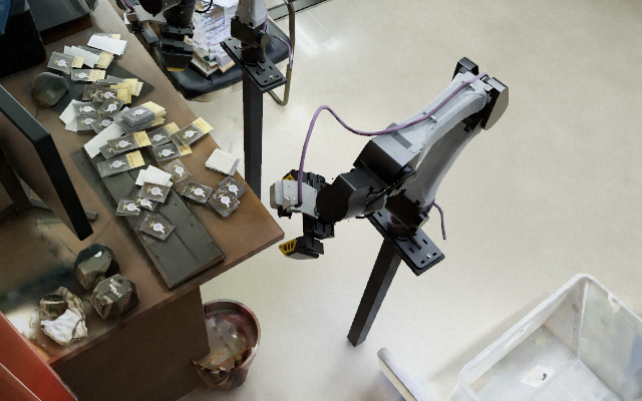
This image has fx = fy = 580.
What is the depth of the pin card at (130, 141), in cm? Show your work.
Physical size ≈ 8.6 cm
Opposite edges: (110, 147), (148, 137)
Size in the image = √((148 - 110)² + (147 - 137)²) = 39 px
Depth = focal length · physical size / size in the image = 580 · 8.6 / 39 = 127.9 cm
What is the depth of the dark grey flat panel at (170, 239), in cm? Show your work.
Physical size ≈ 12.8 cm
Opposite edges: (147, 255), (199, 222)
Size in the image = √((199 - 147)² + (255 - 222)²) = 62 px
Depth = focal length · physical size / size in the image = 580 · 12.8 / 62 = 119.7 cm
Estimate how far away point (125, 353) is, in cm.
126.6
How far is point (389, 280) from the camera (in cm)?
148.7
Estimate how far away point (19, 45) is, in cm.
140.0
